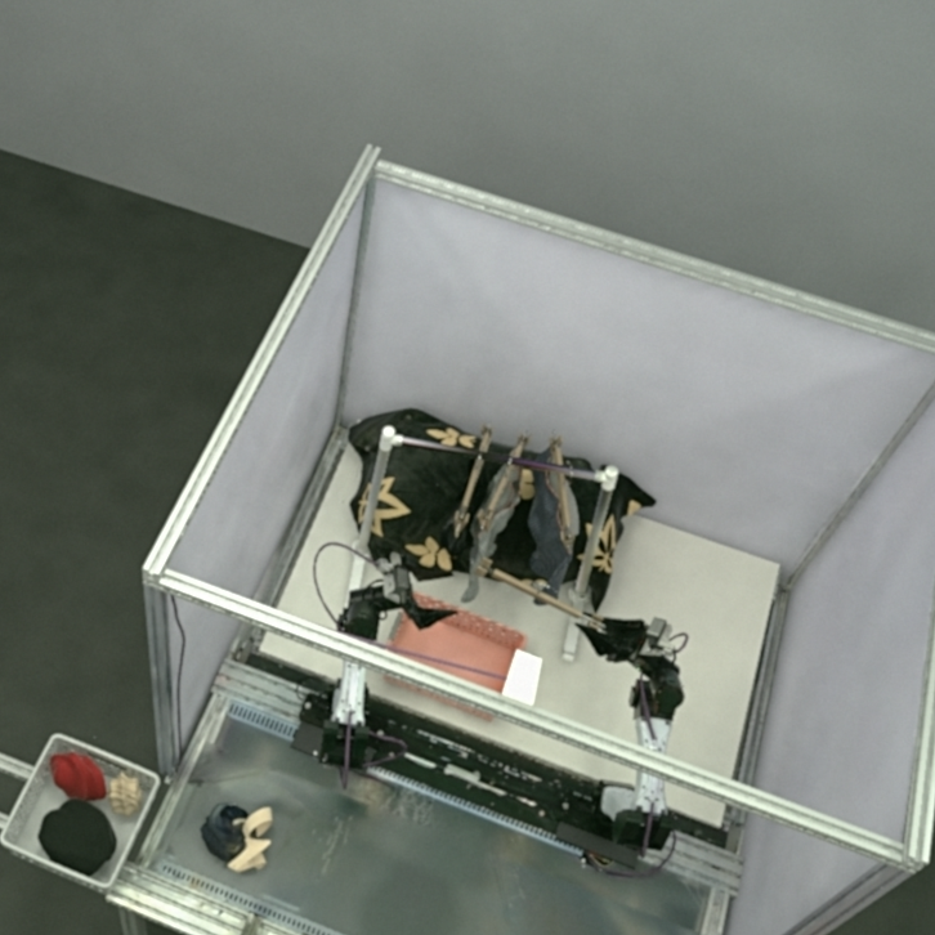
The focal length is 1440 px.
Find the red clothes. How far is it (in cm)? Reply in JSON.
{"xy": [70, 775], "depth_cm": 306.6}
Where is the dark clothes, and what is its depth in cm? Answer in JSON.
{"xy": [93, 840], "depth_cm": 301.0}
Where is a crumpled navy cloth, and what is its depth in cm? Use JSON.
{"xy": [233, 840], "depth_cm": 307.7}
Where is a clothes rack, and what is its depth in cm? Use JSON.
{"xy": [415, 443], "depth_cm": 307.8}
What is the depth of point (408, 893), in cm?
308.3
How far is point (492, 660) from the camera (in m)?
3.389
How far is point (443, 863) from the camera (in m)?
3.121
